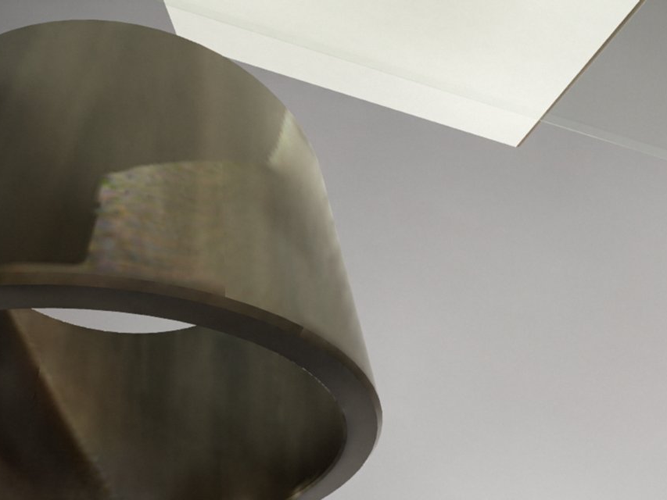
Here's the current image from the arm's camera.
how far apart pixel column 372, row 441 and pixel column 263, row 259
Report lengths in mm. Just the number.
41
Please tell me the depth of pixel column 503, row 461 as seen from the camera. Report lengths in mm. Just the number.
1864
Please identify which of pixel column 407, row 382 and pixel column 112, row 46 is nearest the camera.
pixel column 112, row 46
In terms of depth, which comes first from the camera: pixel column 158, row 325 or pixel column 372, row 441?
pixel column 372, row 441
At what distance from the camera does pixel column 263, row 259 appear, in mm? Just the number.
109
